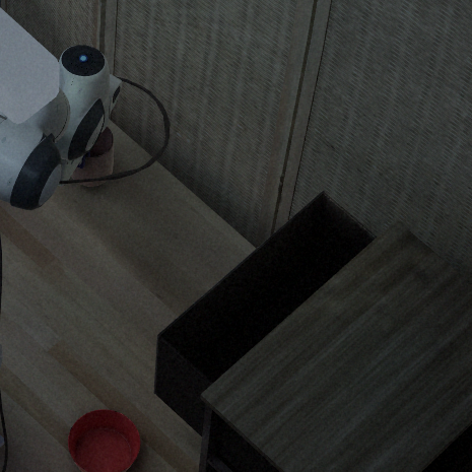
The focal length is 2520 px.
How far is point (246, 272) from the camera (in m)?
3.850
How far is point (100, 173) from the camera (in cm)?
432.7
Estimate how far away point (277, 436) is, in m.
3.642
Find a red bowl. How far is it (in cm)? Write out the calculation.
Location: (114, 430)
Endpoints: (68, 440), (140, 440)
Apparent size = 140 - 68 = 72 px
Physical size ~ 11.7 cm
Depth = focal length * physical size / apparent size = 2520 * 11.7 / 72 = 409.5 cm
